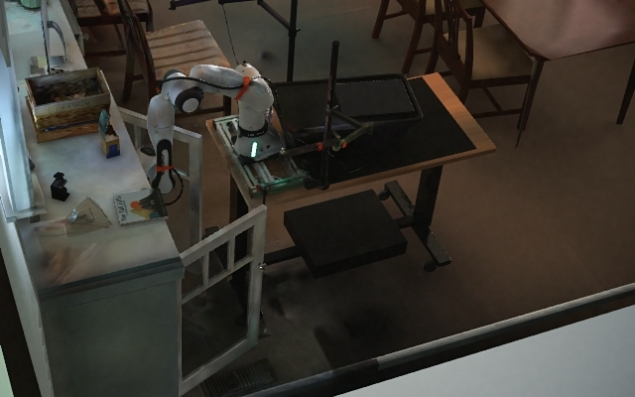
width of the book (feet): 0.6
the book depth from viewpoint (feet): 13.1
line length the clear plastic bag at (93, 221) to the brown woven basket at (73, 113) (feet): 1.8
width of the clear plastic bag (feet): 0.5
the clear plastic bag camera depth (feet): 12.8
